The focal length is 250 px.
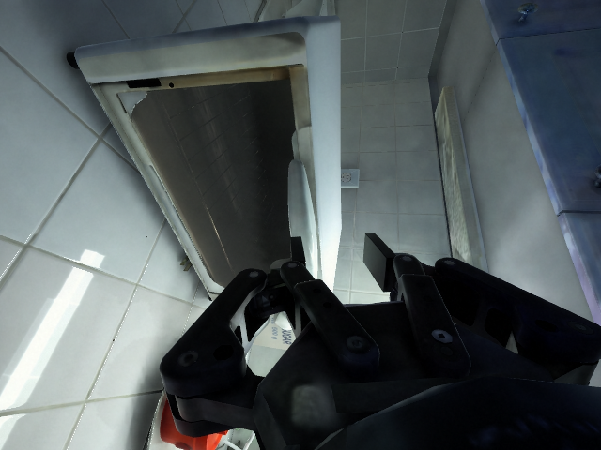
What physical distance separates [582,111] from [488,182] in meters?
0.157

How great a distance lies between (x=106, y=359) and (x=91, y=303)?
0.212 feet

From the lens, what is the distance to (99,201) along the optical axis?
241 mm

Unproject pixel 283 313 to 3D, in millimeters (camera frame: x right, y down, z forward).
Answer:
(-24, 125, 357)

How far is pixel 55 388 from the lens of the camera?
0.213m

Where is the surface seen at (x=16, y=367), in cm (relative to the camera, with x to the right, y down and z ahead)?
(-21.1, 10.6, 18.8)

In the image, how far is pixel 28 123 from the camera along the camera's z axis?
188mm

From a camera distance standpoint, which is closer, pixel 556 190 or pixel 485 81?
pixel 556 190

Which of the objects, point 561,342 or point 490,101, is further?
point 490,101

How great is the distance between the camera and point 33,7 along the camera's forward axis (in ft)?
0.616

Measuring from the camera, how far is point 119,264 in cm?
26.5

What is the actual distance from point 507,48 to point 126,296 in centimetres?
71.0

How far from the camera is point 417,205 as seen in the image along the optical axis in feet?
2.236

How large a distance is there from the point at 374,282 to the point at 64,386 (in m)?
0.543

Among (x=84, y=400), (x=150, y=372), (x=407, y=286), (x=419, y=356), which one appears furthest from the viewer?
(x=150, y=372)

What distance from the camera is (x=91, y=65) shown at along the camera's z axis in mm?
191

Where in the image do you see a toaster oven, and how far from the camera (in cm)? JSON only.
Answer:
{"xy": [254, 117], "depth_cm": 19.8}

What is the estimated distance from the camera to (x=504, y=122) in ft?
1.463
